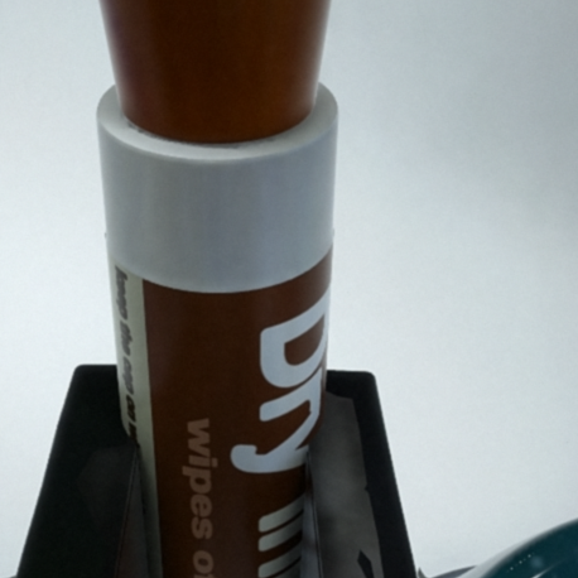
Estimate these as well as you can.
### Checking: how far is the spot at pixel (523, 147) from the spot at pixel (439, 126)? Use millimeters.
About 24 mm.

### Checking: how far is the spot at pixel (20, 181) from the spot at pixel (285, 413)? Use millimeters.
About 212 mm.

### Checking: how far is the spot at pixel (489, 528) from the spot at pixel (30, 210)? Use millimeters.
About 141 mm.

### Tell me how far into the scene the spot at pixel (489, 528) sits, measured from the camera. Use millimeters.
I'd say 254 mm.

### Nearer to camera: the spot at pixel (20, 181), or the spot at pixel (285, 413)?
The spot at pixel (285, 413) is the nearer one.

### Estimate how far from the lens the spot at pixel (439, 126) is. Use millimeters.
Close to 299 mm.

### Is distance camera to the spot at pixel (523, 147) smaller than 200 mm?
no

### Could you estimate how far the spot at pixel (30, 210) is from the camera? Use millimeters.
That's 277 mm.

